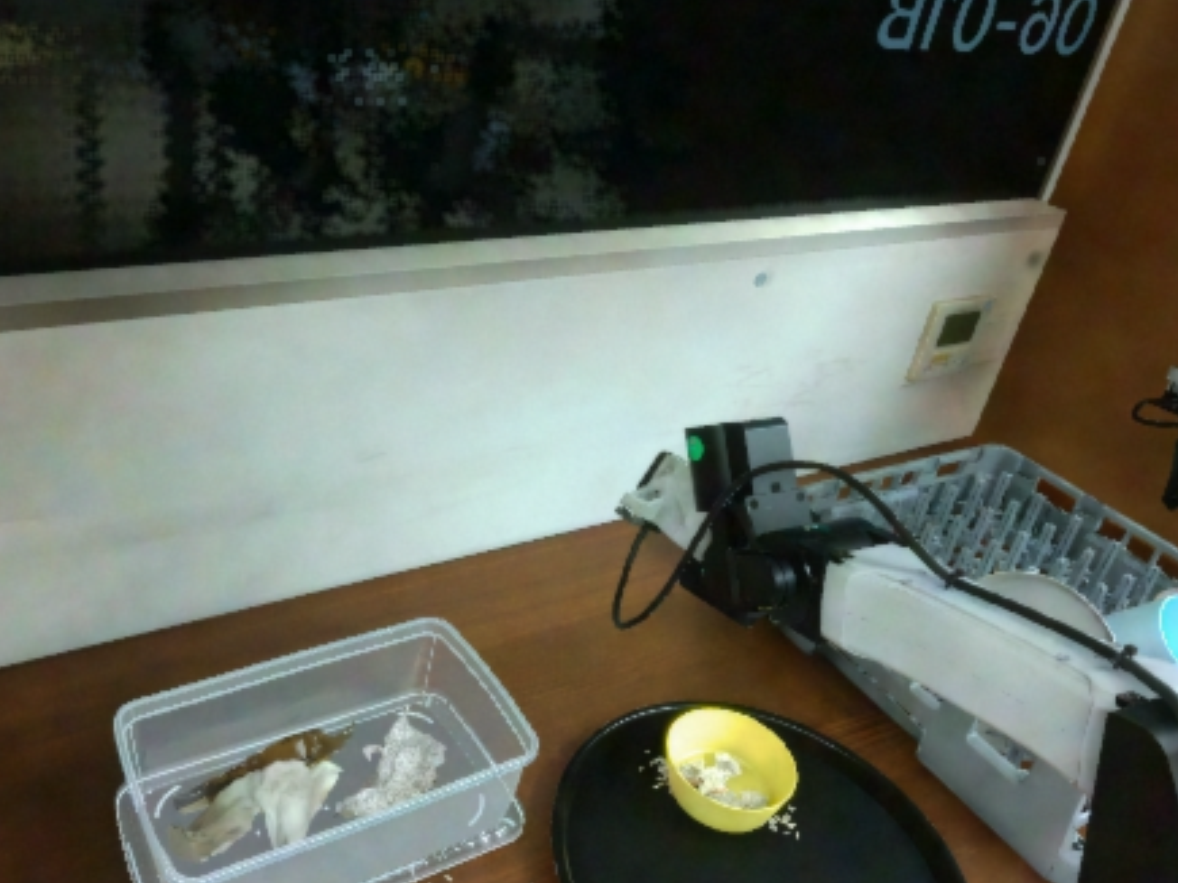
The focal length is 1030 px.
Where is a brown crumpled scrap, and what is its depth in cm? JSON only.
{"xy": [310, 740], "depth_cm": 90.4}
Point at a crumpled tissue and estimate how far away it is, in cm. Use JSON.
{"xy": [399, 751], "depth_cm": 93.6}
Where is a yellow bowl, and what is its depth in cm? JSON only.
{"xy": [751, 743], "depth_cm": 99.4}
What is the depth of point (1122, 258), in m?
1.45
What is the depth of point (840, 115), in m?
1.26
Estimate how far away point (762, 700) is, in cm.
109.2
